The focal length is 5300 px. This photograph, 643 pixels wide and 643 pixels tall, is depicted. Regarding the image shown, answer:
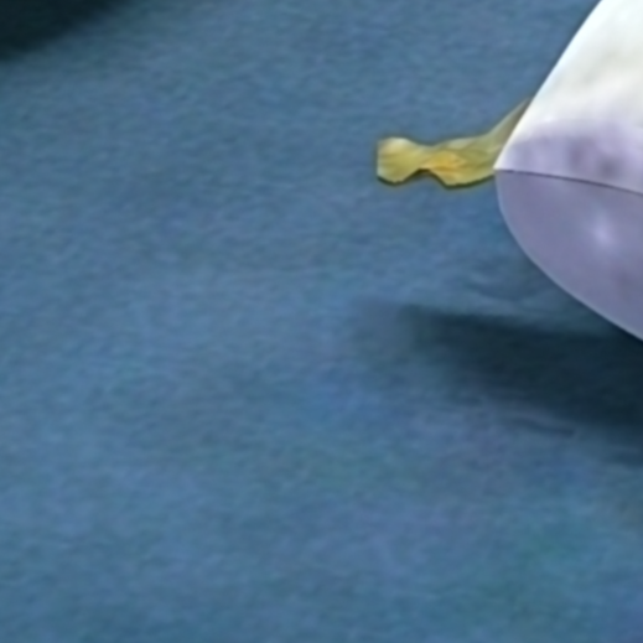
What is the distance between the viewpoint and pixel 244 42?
59.1 cm

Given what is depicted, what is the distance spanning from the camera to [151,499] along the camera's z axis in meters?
0.511

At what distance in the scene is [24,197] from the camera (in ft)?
1.845

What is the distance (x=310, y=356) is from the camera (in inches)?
20.97

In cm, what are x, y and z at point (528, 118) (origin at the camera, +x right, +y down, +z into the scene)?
(2.0, -2.0, 51.5)

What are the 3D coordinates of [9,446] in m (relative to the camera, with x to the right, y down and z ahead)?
(-0.031, 0.012, 0.520)

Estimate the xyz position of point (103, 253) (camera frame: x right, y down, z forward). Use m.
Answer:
(-0.023, -0.007, 0.552)

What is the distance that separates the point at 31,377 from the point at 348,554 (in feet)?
0.152

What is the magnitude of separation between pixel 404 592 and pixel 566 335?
49 mm

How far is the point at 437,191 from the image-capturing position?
56.0 cm

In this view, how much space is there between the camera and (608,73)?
509 millimetres

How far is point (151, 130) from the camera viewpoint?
57.4cm

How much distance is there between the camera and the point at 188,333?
21.14 inches

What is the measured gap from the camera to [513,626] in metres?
0.490
